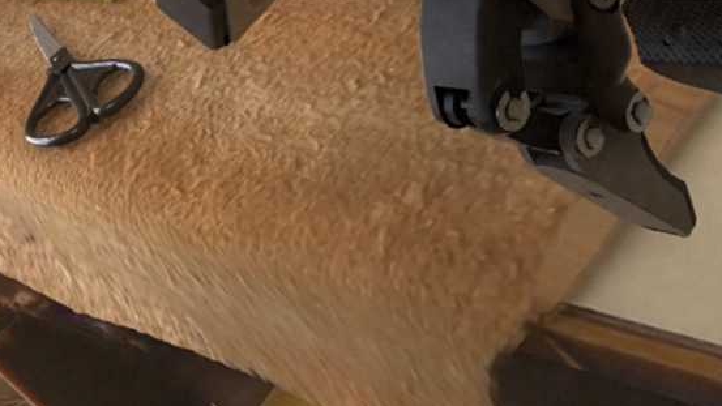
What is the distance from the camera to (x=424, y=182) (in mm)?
367

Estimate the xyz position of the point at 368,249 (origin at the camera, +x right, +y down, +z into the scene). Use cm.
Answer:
(0.3, 1.7, 35.8)

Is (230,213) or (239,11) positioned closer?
(239,11)

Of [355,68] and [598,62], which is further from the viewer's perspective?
[355,68]

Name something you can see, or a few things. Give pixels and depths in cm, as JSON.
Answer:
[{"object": "black handled scissors", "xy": [62, 68], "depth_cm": 55.4}]

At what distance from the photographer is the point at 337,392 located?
41.2 cm

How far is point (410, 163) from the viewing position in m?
0.380

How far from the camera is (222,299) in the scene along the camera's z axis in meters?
0.433

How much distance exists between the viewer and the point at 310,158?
1.360 feet

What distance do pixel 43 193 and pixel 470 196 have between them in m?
0.250

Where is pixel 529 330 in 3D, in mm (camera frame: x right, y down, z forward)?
(53, 41, 312)

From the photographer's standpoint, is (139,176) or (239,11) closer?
(239,11)

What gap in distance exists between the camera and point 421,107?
1.329 ft

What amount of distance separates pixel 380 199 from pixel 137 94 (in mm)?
196

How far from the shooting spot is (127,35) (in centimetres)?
57.2

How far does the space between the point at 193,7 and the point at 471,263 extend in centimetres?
12.6

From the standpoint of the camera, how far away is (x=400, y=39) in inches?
17.78

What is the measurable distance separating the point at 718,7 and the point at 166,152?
28.7 cm
